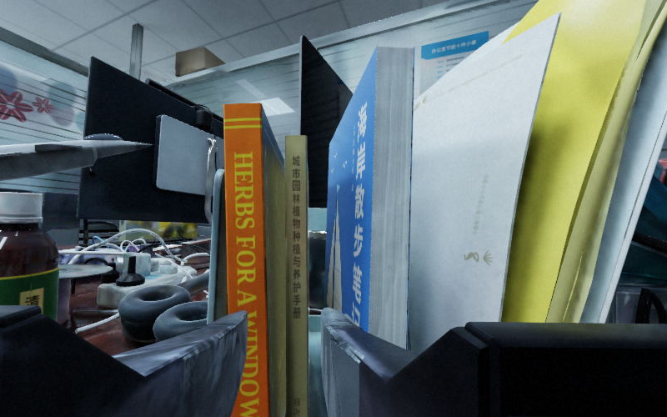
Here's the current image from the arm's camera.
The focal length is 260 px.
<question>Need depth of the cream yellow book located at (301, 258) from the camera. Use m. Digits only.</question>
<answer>0.149</answer>
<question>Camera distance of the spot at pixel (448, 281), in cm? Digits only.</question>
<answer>15.2</answer>
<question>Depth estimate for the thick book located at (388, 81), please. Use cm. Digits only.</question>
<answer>12.0</answer>
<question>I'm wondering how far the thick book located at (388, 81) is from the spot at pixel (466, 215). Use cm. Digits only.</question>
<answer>8.0</answer>
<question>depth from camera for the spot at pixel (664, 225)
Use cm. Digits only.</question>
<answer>19.7</answer>
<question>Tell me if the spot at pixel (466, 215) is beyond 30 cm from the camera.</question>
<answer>No</answer>
